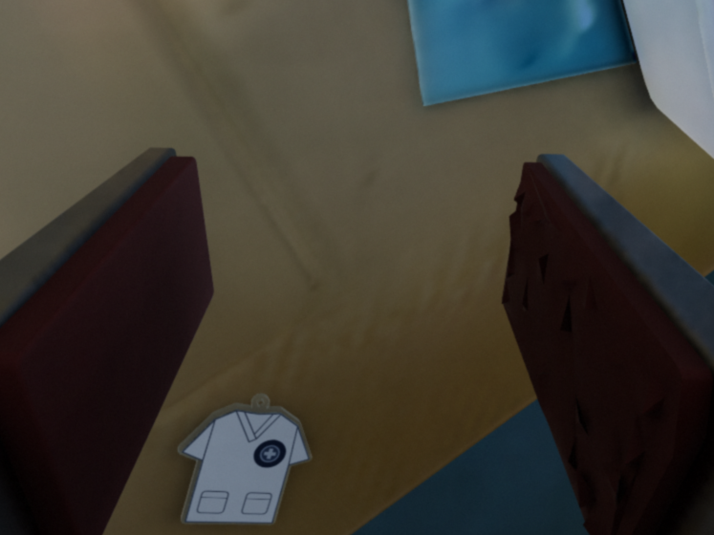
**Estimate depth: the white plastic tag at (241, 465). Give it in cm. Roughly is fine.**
21 cm or so.

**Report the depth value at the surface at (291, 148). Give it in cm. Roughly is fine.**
Looks like 18 cm.

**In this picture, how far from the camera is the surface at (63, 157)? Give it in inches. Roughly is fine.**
6 in.

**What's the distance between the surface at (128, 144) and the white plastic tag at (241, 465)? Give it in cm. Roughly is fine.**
~12 cm

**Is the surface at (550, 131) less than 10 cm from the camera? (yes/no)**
No

